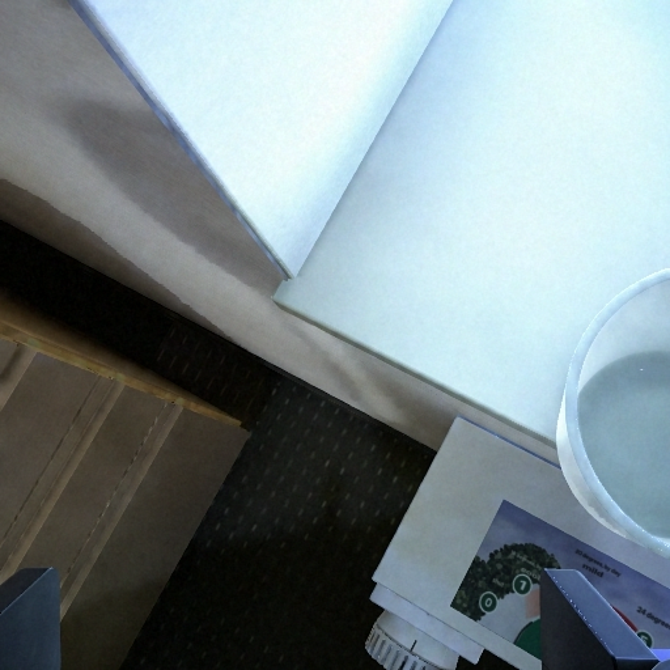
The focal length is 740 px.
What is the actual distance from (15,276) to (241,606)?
697mm

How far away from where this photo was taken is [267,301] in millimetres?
461

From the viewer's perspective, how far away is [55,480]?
661 millimetres

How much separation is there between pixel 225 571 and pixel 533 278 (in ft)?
2.878

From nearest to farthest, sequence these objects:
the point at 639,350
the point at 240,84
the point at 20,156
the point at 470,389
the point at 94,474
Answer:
the point at 240,84, the point at 639,350, the point at 470,389, the point at 20,156, the point at 94,474

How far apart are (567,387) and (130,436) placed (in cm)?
58.1

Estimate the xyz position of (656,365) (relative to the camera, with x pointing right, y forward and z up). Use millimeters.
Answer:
(134, 307, -13)

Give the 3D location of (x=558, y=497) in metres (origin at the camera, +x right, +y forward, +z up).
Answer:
(0.141, 0.467, -0.103)

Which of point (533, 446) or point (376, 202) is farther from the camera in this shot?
point (533, 446)

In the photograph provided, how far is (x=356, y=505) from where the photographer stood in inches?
42.30

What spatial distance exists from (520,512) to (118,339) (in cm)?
90.9

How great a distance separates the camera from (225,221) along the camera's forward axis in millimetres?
302

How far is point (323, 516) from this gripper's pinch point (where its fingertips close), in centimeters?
95.9

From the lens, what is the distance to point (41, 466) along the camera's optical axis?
61.2cm

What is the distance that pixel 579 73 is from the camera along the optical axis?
35.7 centimetres

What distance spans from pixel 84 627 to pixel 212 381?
1.392ft

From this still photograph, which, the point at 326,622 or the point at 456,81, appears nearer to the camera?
the point at 456,81

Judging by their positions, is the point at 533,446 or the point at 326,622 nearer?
the point at 533,446

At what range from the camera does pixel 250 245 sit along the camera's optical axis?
1.054 ft

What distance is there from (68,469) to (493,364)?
18.46 inches

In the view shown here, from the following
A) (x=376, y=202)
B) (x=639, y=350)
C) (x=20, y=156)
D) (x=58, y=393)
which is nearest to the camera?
(x=639, y=350)

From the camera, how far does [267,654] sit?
3.442ft

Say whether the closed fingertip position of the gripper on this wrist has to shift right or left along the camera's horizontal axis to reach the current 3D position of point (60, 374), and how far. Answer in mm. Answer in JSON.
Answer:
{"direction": "left", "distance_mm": 209}

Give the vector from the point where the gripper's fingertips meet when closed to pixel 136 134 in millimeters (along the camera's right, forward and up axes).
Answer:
(-60, 100, 119)

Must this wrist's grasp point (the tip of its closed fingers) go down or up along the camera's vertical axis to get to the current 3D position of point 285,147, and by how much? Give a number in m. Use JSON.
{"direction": "up", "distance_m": 0.125}

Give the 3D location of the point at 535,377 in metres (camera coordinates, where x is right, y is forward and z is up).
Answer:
(0.089, 0.325, -0.019)

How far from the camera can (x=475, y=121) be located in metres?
0.361
